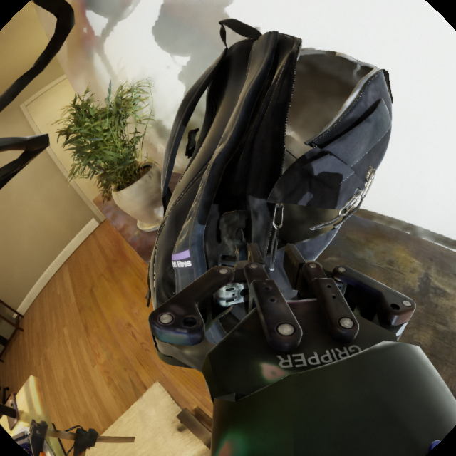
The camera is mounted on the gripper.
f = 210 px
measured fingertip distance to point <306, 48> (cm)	34
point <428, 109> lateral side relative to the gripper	right
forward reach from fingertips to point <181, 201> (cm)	9
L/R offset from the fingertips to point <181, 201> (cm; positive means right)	-9
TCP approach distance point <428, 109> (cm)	7
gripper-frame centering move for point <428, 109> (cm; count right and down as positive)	(26, -19)
